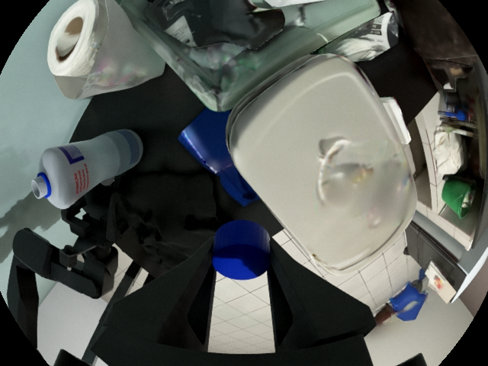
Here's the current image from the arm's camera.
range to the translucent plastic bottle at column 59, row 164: 135 mm
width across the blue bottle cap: 29 mm
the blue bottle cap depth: 83 mm
